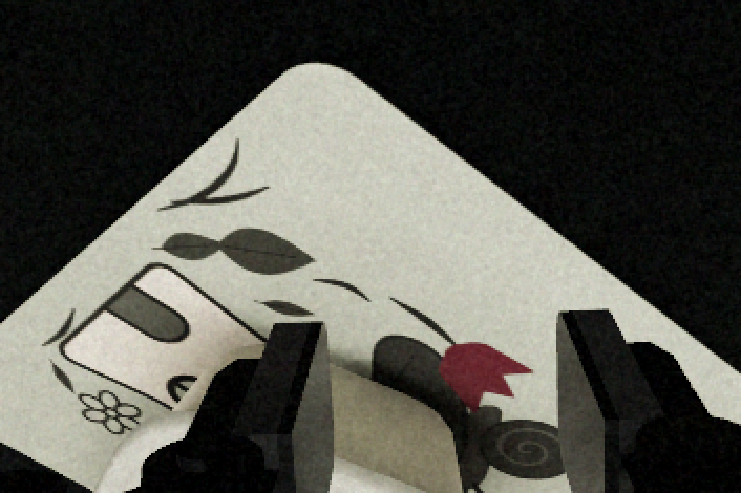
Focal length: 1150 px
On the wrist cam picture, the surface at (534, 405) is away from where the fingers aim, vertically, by 9.8 cm down.
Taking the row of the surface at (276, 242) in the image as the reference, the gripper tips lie below it.
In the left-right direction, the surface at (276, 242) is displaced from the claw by 4.6 cm left.
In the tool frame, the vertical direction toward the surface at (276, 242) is down.
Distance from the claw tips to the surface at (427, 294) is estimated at 19.5 cm.
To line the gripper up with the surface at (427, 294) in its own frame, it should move 0.1 cm left and 5.2 cm down.
